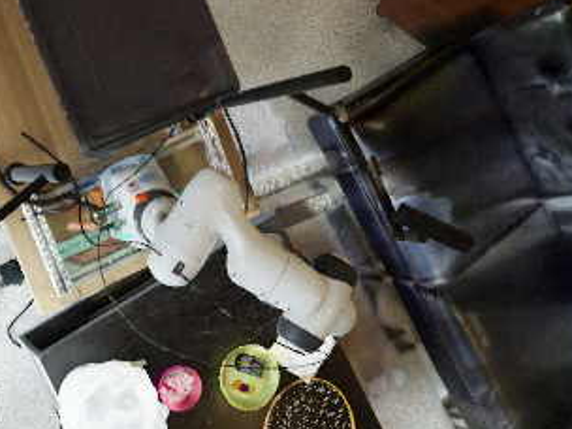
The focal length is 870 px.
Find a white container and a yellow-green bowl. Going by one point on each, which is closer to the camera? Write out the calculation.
White container: pixel (95, 424), depth ~ 225.4 cm
Yellow-green bowl: pixel (254, 401), depth ~ 251.2 cm
Depths: 225.4 < 251.2
Answer: white container
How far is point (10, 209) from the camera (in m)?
1.570
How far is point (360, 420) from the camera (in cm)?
263.0
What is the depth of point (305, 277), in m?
1.739
